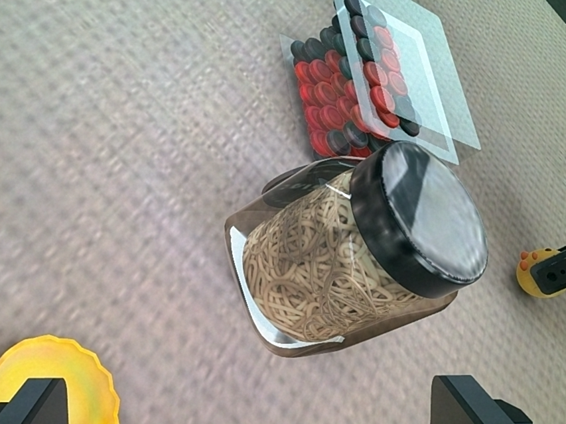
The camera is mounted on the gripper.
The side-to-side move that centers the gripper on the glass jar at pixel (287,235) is 2 cm right.
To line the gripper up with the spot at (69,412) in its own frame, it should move 6 cm left and 4 cm down.
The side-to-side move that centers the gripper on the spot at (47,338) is 7 cm left.
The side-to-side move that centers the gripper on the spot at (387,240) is 6 cm right.
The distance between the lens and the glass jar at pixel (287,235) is 31 cm.
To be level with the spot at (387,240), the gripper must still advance 14 cm.
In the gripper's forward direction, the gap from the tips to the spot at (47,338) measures 9 cm.
